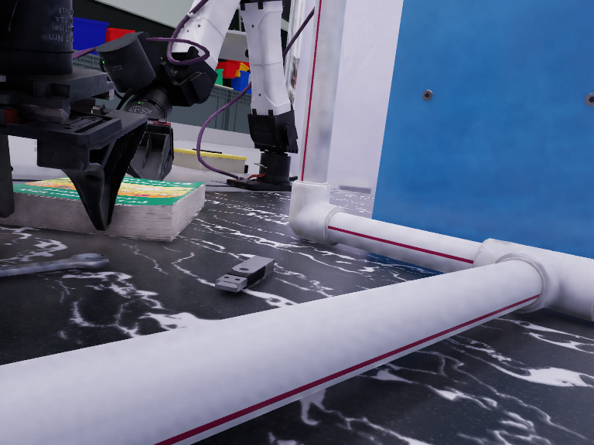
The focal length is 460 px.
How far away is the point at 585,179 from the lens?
0.345 m

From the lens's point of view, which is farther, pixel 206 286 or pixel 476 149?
pixel 476 149

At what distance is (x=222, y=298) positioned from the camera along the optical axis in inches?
8.74

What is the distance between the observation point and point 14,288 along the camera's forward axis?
0.663 feet

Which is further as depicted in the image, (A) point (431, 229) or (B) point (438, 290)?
(A) point (431, 229)

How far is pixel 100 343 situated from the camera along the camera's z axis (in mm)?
160

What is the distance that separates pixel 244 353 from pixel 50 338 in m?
0.091

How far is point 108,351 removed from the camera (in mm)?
90

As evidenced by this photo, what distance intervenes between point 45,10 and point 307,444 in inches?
8.36

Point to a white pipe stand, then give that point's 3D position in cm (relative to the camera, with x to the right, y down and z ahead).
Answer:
(297, 354), at (0.0, 3.3, 11.5)

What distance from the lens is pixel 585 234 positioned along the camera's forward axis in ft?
1.139

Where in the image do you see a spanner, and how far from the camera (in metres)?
(34, 267), 0.223 metres

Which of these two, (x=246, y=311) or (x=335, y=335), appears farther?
(x=246, y=311)

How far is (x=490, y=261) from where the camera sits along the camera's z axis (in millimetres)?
280

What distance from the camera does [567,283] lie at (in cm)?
25.1

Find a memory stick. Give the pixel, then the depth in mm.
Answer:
[257,267], 254 mm

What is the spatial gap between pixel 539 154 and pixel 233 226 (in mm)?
263

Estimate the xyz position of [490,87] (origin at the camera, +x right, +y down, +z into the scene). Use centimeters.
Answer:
(15.9, -11.1, 38.0)

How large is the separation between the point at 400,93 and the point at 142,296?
309mm

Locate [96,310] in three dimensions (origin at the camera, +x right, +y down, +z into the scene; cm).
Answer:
(-8.2, 3.6, 18.9)
